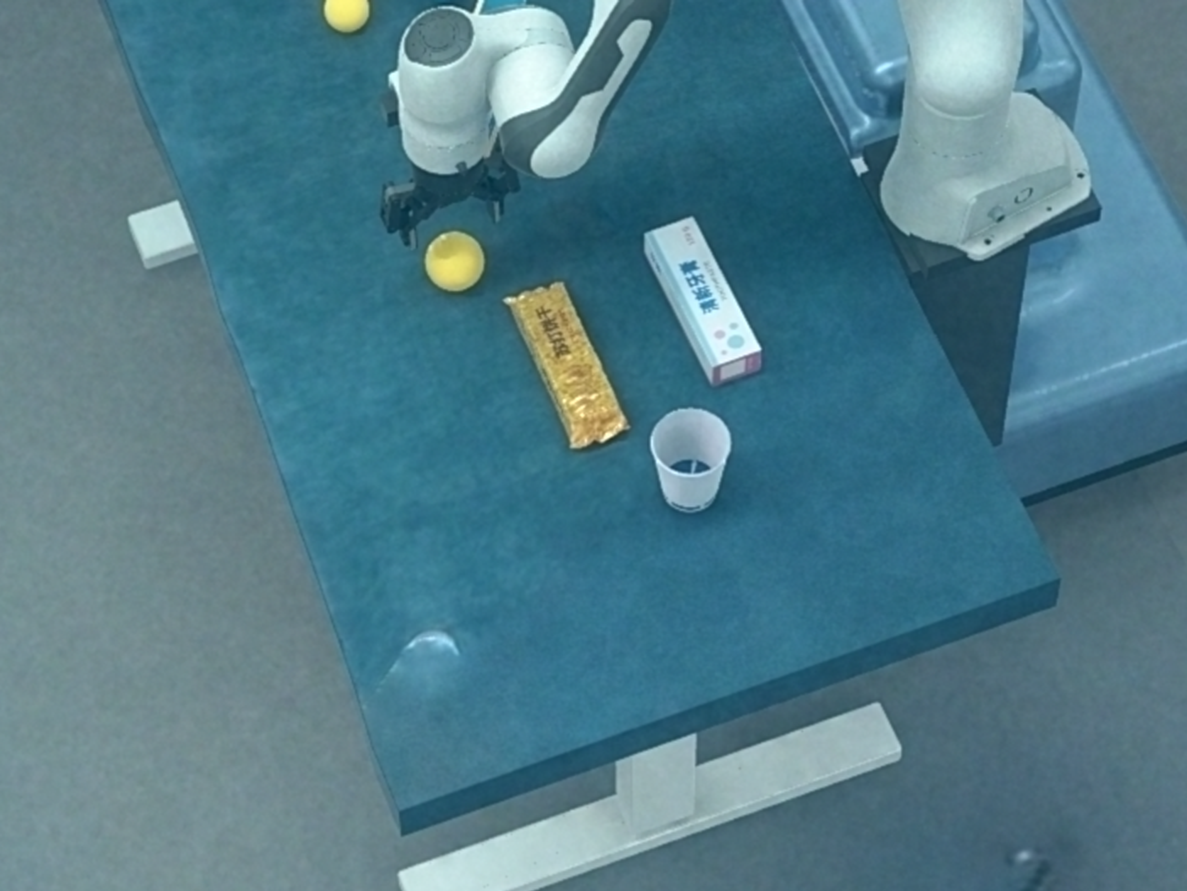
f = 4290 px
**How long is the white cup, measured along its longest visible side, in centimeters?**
about 11 cm

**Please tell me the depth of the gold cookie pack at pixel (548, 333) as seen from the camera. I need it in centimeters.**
about 451 cm

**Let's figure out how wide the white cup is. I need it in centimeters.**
about 7 cm

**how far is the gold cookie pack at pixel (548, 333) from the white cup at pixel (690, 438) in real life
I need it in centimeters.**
about 20 cm

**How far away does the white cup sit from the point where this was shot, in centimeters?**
about 443 cm

